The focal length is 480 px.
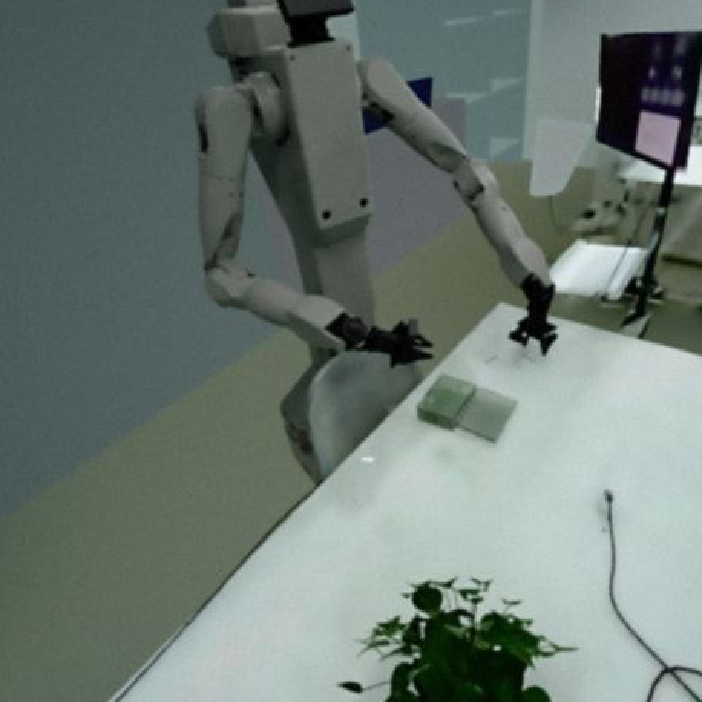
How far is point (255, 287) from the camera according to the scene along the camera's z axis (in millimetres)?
1248

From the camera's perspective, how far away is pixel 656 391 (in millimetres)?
1280

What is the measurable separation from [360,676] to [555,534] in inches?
19.04

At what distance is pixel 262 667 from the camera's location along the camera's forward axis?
2.947 feet

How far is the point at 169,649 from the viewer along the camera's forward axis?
95.6cm

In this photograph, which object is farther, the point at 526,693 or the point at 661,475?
the point at 661,475

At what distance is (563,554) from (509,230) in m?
0.881

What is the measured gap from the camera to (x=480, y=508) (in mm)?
1083

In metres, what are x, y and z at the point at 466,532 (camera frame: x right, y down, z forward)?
(0.258, 0.401, 1.041)

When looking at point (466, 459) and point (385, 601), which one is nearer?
point (385, 601)

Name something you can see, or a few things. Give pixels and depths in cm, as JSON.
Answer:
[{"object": "clear plastic box", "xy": [452, 408], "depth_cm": 135.2}, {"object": "green plant", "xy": [483, 684], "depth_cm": 61.9}]

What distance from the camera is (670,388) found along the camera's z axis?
1281mm

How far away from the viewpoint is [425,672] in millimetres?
636

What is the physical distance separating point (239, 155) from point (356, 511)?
2.976ft

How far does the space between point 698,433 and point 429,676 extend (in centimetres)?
95.6

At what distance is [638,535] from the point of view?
96.6 cm

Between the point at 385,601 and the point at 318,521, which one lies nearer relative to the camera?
the point at 385,601

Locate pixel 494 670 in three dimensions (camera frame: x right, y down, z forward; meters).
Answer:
(0.197, 0.435, 0.640)
